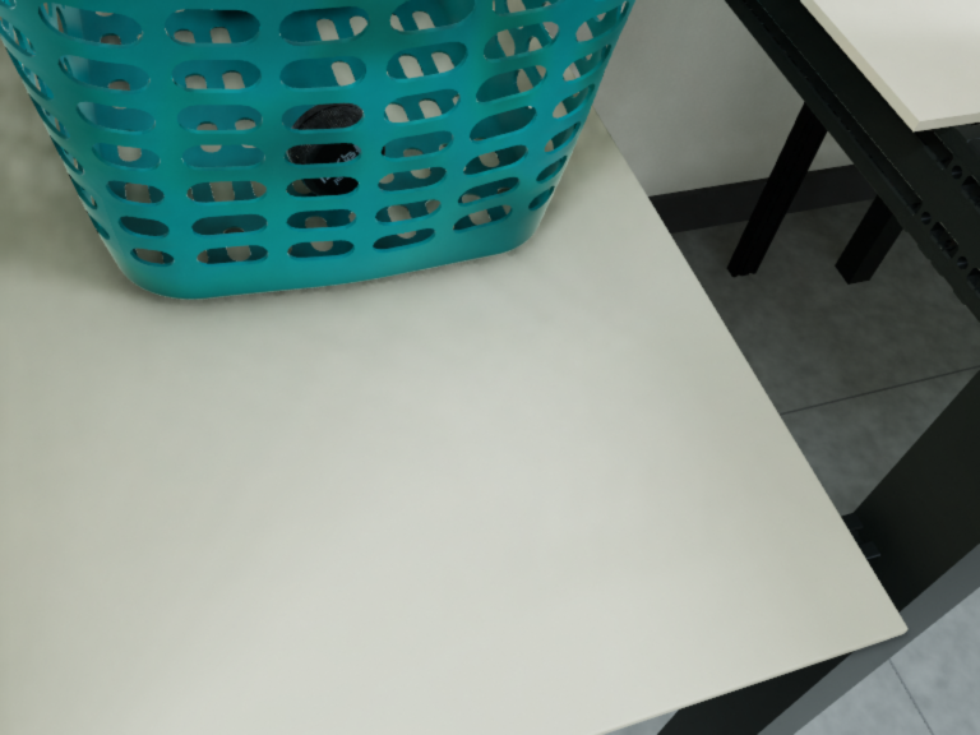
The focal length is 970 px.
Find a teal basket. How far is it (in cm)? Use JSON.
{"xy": [278, 58], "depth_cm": 29.3}
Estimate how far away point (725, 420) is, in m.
0.398
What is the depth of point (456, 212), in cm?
39.0
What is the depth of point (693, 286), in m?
0.441
